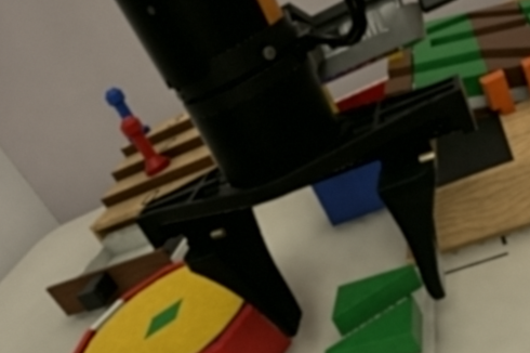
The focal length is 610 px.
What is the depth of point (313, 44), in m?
0.242
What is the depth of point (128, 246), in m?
0.624
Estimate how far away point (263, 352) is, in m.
0.350
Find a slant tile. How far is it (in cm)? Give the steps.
Pixel: (374, 305)
Opposite edges: (339, 333), (434, 311)
Size in the image = √((434 - 339)² + (333 - 311)²) = 98 px
Real size ≈ 5.2 cm
Depth = focal length · real size / size in the image = 610 · 5.2 / 98 = 32.4 cm
